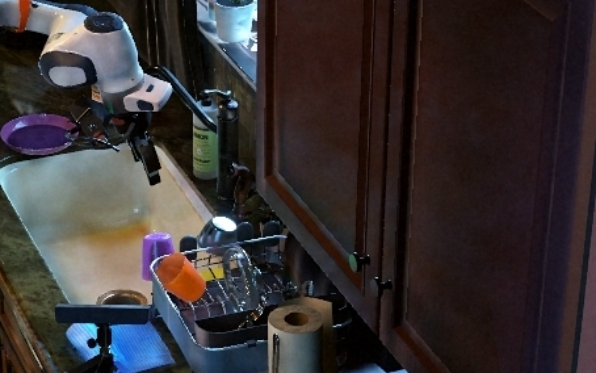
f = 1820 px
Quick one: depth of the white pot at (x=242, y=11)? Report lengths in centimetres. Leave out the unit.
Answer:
411
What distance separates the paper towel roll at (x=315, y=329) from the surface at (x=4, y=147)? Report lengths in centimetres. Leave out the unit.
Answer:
140
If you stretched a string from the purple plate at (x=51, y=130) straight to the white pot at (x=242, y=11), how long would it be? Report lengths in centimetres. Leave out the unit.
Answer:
58
